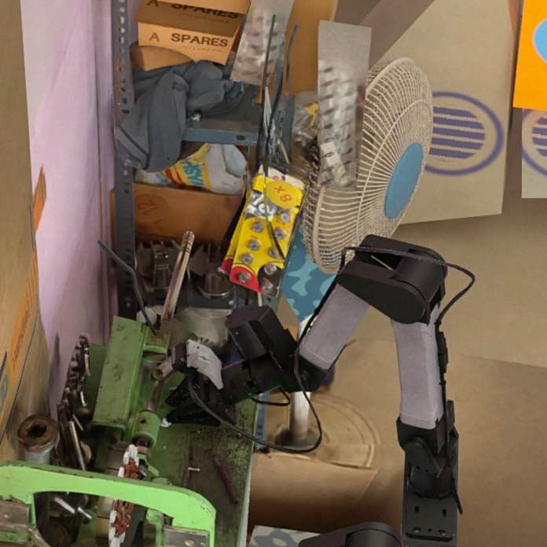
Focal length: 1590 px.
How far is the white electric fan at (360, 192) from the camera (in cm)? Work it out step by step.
Physical size ~ 42.1 cm
Edges: (320, 269), (423, 71)
Apparent size = sqrt((423 - 320)**2 + (269 - 71)**2) = 223 px
Distance from the camera = focal length * physical size / apparent size = 1590 * 42.1 / 223 = 300.2 cm
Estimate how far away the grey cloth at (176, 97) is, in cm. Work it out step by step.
Physical size ~ 19.7 cm
Edges: (169, 168), (181, 53)
Apparent size = sqrt((181 - 169)**2 + (168 - 53)**2) = 116 px
Distance from the camera = focal length * physical size / apparent size = 1590 * 19.7 / 116 = 270.0 cm
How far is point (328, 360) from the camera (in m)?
2.236
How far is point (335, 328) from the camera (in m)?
2.199
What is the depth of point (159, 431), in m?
2.394
